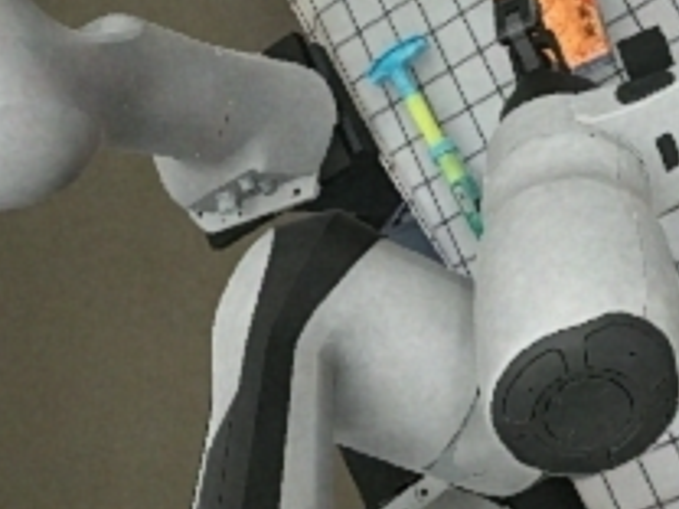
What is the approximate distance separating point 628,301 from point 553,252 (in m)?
0.033

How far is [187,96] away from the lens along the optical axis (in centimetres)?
58.3

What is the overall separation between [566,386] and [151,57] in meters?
0.442

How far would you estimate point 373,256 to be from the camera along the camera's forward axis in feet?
0.982

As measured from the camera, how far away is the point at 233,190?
74.1cm

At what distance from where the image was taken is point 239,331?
28.2 centimetres

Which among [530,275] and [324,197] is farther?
[324,197]

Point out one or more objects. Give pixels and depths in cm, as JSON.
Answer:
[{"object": "green toy pump", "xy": [403, 50], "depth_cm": 66.8}]

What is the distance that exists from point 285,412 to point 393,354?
66 millimetres

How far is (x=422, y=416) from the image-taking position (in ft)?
0.947

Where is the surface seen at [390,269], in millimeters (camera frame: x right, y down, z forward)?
(26, 6, 298)

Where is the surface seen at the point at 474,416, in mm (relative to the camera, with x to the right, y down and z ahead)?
(61, 69, 283)

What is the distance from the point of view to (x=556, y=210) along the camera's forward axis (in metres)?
0.246

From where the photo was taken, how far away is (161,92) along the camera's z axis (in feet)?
1.835

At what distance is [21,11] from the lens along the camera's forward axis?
0.461 metres

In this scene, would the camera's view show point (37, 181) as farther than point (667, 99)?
Yes

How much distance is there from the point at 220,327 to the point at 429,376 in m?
0.090

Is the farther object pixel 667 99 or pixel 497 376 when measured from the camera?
pixel 667 99
